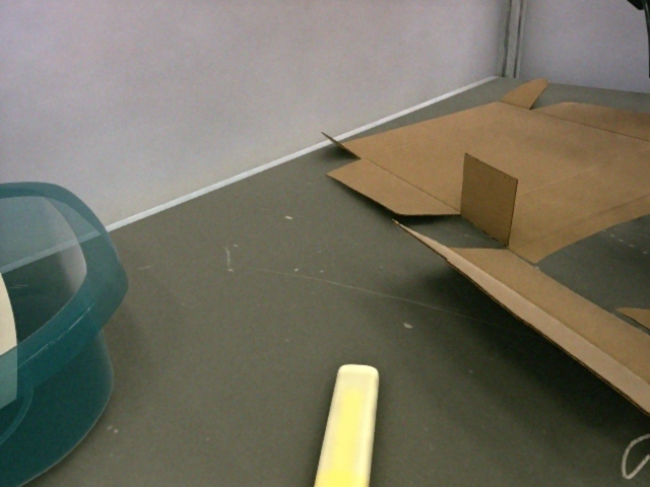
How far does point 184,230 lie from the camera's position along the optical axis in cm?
45.9

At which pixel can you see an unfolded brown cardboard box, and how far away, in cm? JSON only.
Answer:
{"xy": [548, 155], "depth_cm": 51.1}

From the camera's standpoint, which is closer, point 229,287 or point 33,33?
point 229,287

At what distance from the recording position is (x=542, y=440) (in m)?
0.23

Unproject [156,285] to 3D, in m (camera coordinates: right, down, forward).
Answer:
(-0.133, 0.033, 0.384)

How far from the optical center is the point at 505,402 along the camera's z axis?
0.26 metres

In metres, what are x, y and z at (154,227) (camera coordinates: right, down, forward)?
(-0.165, -0.015, 0.470)

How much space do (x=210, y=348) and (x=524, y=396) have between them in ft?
0.62

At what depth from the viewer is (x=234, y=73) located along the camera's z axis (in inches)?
21.59

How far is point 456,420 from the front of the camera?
249mm

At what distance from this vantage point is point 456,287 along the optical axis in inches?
13.53

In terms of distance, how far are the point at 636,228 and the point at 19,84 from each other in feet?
1.73

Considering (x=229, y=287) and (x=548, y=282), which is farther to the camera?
(x=229, y=287)

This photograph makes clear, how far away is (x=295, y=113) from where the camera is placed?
62.2cm

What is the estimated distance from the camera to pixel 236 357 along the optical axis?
305 millimetres

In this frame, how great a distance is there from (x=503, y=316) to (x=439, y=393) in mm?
79

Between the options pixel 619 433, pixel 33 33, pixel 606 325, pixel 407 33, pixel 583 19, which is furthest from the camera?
pixel 583 19

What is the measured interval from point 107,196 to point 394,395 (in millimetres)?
376
